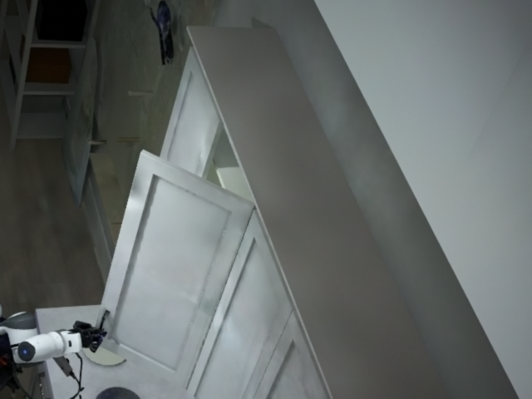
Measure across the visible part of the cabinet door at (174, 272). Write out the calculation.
True span ≈ 38.6 cm
Endpoints: (114, 251), (222, 290)
Apparent span = √((222 - 114)² + (290 - 251)²) = 115 px
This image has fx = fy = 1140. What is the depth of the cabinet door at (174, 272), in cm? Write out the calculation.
Distance = focal length · true span / apparent span = 1140 · 38.6 / 115 = 382.6 cm
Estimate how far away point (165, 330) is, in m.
3.931
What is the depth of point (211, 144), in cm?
374.2
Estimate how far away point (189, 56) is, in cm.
392.4
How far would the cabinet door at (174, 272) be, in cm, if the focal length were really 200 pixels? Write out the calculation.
Distance = focal length · true span / apparent span = 200 · 38.6 / 115 = 67.1 cm
